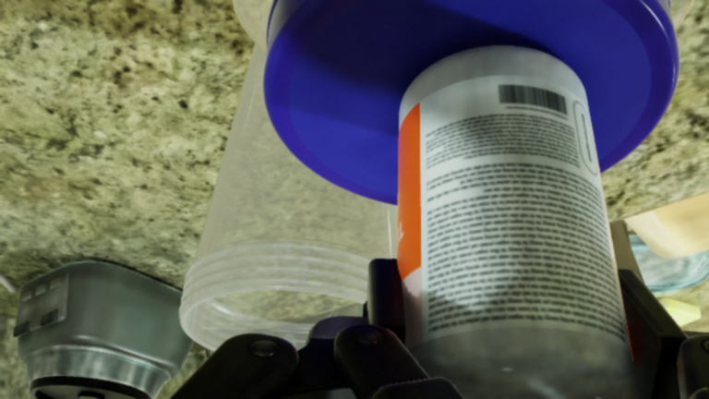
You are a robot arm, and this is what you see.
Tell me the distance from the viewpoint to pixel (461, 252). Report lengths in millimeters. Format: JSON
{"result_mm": 141}

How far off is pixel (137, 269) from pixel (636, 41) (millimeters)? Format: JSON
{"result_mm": 624}

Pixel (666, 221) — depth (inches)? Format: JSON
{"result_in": 30.0}

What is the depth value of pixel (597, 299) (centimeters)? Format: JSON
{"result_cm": 13.6}

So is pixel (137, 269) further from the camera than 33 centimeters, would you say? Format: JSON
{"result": true}

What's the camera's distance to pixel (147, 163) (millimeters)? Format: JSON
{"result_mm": 537}

